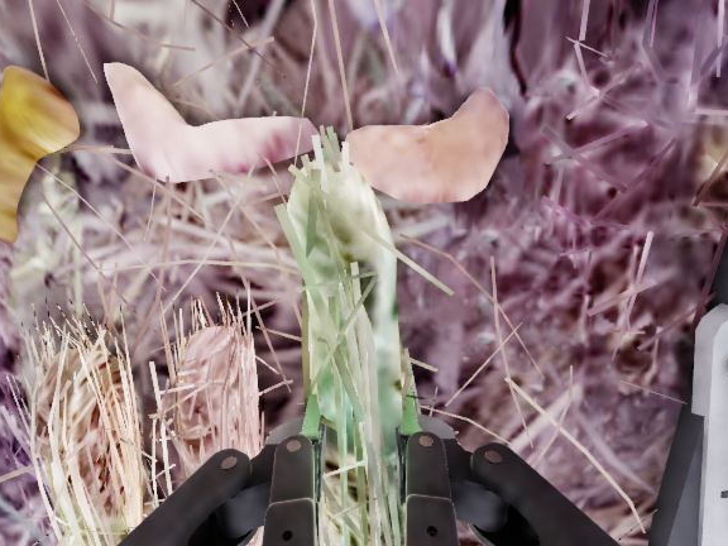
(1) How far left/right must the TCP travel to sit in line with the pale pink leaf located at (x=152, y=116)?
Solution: Roughly 0.08 m to the left for the pale pink leaf located at (x=152, y=116).
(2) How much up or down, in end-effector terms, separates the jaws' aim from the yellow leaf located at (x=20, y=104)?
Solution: Move 0.12 m up.
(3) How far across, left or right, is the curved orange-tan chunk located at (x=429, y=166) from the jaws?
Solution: Close to 0.03 m to the right.
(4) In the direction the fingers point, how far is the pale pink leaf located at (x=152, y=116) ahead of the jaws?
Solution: Roughly 0.02 m.
